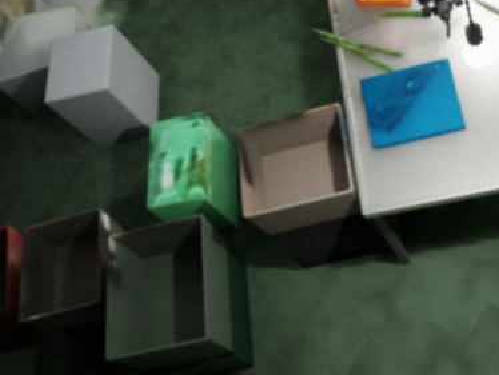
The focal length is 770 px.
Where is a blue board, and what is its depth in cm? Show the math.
Pixel: (402, 110)
Edge pixels: (367, 116), (457, 93)
Apparent size = √((457 − 367)² + (116 − 93)²) = 93 px
Physical size ≈ 40.3 cm
Distance = focal length × physical size / apparent size = 770 × 40.3 / 93 = 333.7 cm
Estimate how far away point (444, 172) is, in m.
3.19
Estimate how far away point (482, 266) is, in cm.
378.5
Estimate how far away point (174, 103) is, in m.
4.75
